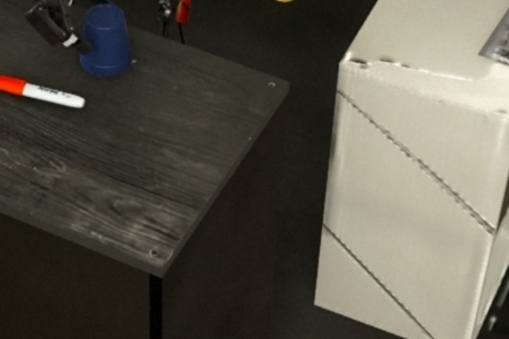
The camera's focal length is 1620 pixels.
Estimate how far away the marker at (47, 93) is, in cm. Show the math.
Real size ≈ 8.8 cm
Endpoints: (23, 88), (84, 103)
Size in pixels = √((84 - 23)² + (103 - 88)²) = 63 px
Depth = focal length × real size / size in pixels = 1620 × 8.8 / 63 = 226.3 cm
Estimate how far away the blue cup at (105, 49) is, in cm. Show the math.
Real size ≈ 10.4 cm
Endpoints: (105, 3), (105, 76)
Size in pixels = 76 - 3 = 73 px
Depth = focal length × real size / size in pixels = 1620 × 10.4 / 73 = 230.8 cm
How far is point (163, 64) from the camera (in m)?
2.318
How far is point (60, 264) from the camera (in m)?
2.155
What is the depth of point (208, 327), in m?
2.353
